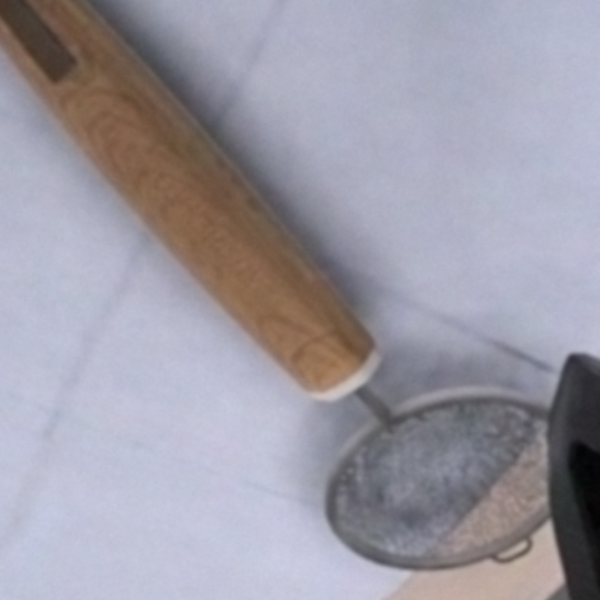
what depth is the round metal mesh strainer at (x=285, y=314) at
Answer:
154 mm
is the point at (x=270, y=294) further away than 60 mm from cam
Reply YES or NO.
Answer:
YES
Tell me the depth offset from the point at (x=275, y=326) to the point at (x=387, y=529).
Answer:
57 mm
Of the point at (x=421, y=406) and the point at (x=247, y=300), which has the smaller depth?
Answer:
the point at (x=247, y=300)
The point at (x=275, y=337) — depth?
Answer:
157 mm
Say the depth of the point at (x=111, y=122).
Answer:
131 mm
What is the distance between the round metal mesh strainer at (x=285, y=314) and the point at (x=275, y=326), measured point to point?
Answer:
3 mm
